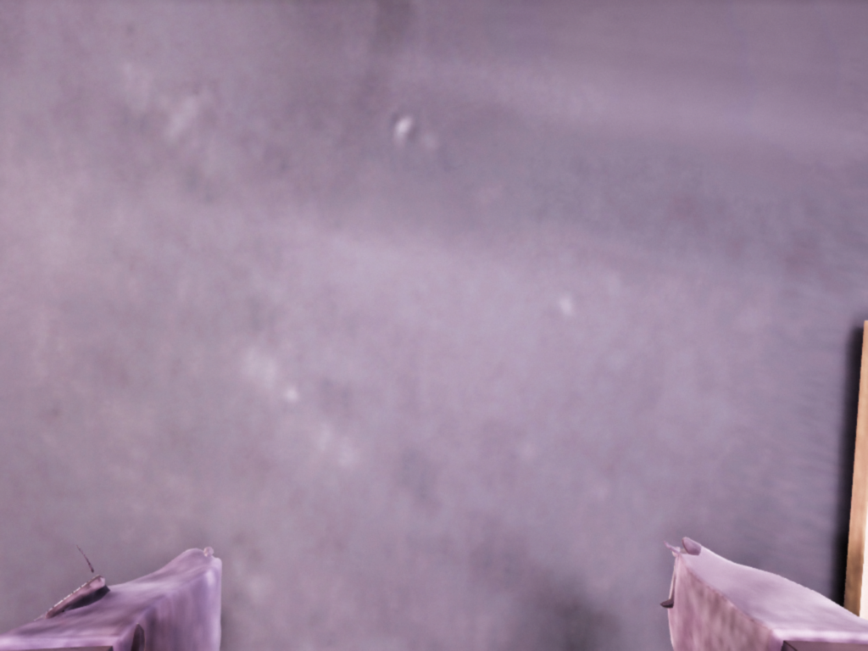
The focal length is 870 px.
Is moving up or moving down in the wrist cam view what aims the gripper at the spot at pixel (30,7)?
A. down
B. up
B.
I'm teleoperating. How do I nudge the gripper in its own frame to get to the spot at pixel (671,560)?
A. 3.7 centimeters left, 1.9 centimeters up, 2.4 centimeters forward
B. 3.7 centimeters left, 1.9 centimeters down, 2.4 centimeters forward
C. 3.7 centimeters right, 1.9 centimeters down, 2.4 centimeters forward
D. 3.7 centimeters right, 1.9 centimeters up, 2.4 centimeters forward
C.
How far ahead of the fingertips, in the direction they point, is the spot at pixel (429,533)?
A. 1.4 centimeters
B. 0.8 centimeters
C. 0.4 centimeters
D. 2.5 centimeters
D.
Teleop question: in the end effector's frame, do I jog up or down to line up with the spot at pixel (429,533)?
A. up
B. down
B.
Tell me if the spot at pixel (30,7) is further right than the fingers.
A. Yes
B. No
B.
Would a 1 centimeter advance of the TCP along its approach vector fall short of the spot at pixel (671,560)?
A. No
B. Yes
B.
